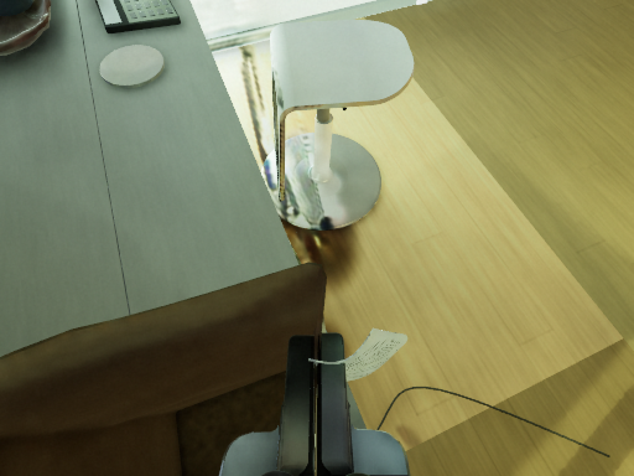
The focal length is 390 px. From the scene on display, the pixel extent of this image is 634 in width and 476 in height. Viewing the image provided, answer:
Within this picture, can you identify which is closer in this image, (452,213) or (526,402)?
(526,402)

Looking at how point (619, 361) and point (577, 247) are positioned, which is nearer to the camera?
point (619, 361)

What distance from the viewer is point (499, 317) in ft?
4.355

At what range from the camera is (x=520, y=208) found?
155.1cm

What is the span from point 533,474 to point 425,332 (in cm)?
47.6

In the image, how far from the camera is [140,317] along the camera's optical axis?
3.77 inches

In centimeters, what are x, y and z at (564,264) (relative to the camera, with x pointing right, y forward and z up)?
(91.1, 143.3, -9.8)

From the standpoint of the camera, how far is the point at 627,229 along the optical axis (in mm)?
1513

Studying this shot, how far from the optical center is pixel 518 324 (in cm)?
131.8

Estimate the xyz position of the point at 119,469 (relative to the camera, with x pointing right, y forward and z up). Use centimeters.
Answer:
(-14.4, 28.3, -16.8)

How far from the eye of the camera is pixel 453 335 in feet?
4.247

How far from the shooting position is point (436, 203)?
61.16 inches

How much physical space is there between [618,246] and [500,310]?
0.573 m

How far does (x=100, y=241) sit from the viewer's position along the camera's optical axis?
1.806 feet

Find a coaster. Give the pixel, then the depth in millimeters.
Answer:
(118, 72), 714 millimeters

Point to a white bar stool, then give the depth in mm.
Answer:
(301, 52), 1104 mm

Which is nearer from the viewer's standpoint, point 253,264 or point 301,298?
point 301,298

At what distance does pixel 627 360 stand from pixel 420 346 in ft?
2.212

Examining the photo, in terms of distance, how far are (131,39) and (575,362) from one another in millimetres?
1526
